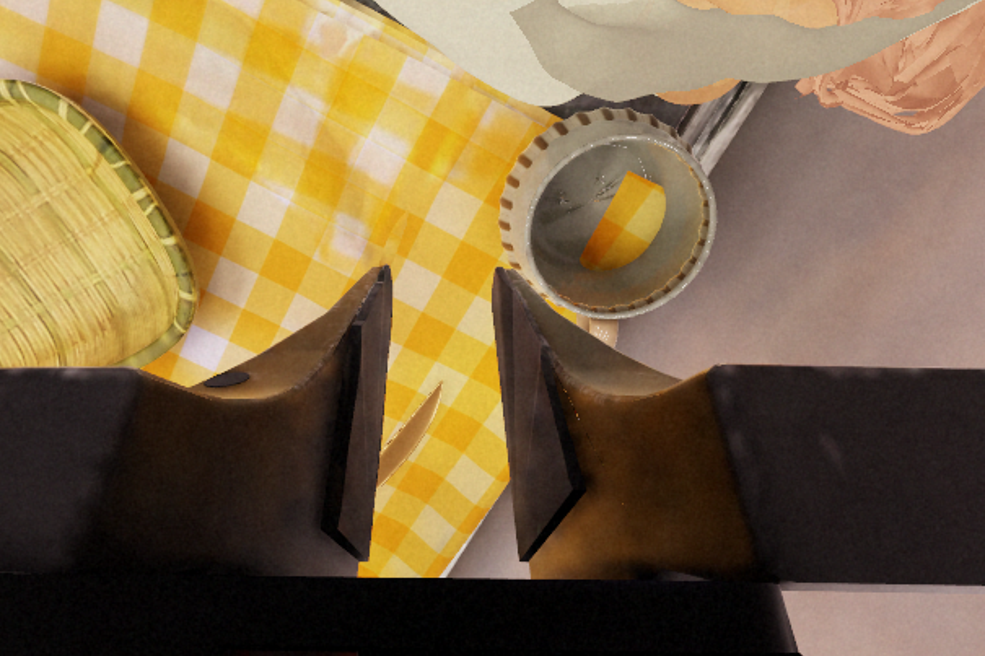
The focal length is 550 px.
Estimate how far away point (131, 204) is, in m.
0.31
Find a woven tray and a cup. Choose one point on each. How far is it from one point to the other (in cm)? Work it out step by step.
Woven tray: at (52, 253), depth ≈ 33.5 cm
Cup: at (596, 155), depth ≈ 30.2 cm
Offset in the image plane ≈ 32.7 cm
Depth offset = 33.5 − 30.2 = 3.3 cm
Total distance = √(offset in the image plane² + depth offset²) = √(32.7² + 3.3²) = 32.9 cm
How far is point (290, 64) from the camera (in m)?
0.29
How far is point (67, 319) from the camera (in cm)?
35.0
